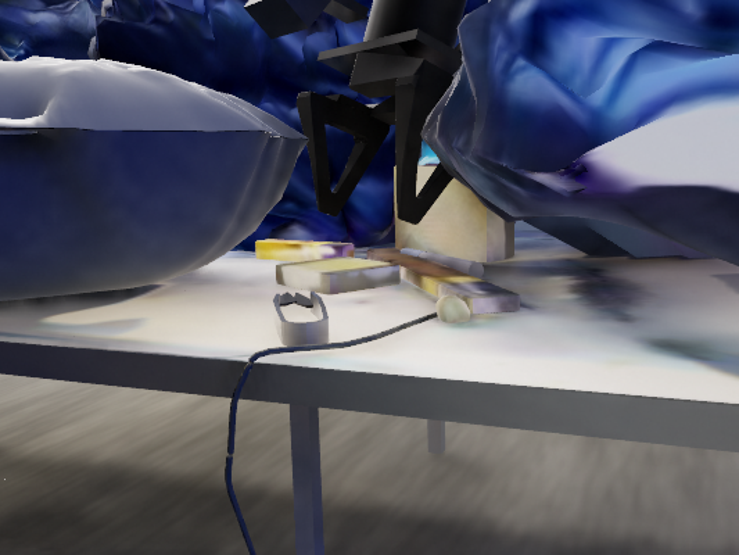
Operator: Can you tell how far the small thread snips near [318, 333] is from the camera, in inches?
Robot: 12.7 inches
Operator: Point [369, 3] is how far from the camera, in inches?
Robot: 25.6 inches
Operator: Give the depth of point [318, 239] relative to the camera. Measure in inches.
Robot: 26.1 inches
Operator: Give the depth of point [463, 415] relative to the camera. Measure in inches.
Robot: 11.1 inches
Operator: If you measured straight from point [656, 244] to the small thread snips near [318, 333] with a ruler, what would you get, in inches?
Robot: 12.4 inches
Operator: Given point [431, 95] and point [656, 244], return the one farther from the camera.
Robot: Point [656, 244]
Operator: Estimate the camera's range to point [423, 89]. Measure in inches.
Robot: 16.8 inches
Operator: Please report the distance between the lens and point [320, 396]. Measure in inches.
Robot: 11.8 inches
